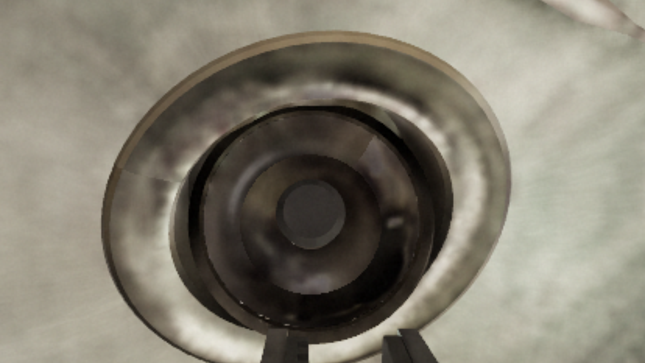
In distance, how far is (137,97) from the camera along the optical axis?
79 millimetres

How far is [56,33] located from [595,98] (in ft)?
0.354

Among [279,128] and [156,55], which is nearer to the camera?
[156,55]

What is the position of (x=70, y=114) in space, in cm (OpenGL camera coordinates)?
(-4.6, 1.2, -7.7)

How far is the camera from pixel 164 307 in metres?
0.106

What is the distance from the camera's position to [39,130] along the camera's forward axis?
0.077m

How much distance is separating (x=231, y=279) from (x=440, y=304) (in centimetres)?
6.1

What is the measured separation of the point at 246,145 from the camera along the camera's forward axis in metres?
0.120

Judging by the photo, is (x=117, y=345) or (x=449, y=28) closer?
(x=449, y=28)

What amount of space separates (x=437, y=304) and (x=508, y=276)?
22mm

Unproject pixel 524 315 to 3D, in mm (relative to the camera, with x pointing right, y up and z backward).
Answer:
(61, -41, -133)

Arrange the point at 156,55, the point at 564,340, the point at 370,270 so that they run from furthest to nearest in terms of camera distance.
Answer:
the point at 564,340, the point at 370,270, the point at 156,55

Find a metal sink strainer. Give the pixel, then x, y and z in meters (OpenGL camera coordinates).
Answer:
(289, 195), at (-0.009, -0.004, -0.108)

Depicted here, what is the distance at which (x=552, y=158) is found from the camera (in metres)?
0.107

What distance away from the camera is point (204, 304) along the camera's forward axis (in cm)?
11.3

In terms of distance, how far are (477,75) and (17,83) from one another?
0.285 ft

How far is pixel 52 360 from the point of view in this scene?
0.340ft

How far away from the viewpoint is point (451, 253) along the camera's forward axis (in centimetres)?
11.9
